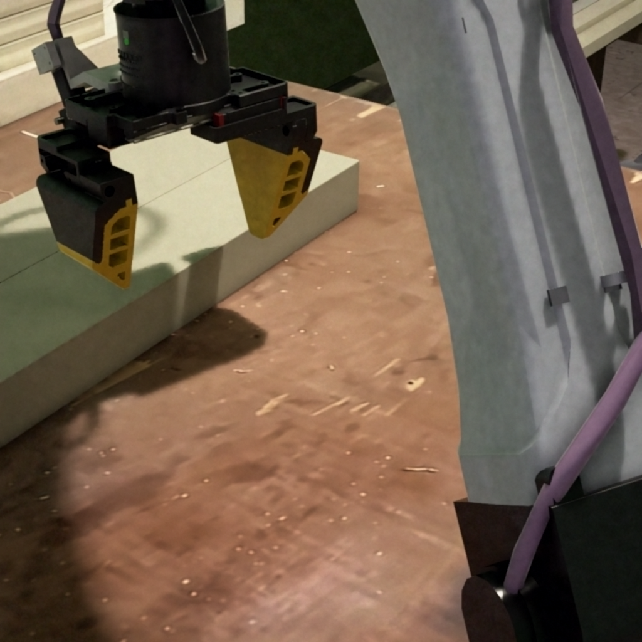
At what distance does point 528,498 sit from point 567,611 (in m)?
0.035

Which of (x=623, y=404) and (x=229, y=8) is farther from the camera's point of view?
(x=229, y=8)

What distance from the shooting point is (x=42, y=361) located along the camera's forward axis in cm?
71.5

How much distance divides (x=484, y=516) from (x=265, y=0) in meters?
2.169

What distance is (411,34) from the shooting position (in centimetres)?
43.3

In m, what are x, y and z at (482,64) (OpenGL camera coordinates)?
(0.050, 0.079, -0.419)

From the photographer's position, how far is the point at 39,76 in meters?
1.115

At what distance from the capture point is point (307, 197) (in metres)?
0.902

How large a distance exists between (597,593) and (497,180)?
128 mm

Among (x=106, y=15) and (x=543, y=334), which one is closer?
(x=543, y=334)

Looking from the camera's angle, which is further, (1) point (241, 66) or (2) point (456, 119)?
(1) point (241, 66)

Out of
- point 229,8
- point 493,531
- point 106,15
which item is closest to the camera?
point 493,531

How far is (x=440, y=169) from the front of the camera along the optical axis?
437 mm

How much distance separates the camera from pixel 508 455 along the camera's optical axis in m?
0.423

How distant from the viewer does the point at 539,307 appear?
0.418 meters

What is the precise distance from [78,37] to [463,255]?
2.600 feet

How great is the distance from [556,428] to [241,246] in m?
0.459

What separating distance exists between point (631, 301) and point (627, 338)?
0.017 meters

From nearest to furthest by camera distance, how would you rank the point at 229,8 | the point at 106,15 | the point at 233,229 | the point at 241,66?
1. the point at 233,229
2. the point at 106,15
3. the point at 229,8
4. the point at 241,66

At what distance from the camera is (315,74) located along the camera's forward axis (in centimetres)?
269.6

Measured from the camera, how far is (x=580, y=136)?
0.430 m

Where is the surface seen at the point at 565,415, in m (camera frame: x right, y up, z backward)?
(0.075, -0.029, -0.416)

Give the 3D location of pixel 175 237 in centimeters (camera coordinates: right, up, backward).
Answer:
(-8.9, 5.1, -83.8)
